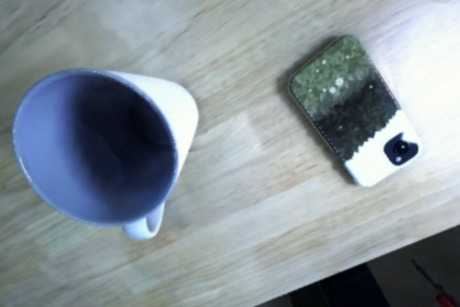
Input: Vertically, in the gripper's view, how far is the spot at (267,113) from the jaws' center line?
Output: 2.7cm up.
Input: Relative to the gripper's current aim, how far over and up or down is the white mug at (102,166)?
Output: 8.9cm to the left, then 1.2cm up.
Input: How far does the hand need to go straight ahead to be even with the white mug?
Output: ~8.4cm.
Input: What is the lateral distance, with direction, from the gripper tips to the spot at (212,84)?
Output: 1.3cm to the left.
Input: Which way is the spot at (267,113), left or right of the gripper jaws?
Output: Right.
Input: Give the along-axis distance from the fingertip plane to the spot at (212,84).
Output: ~17.1cm.
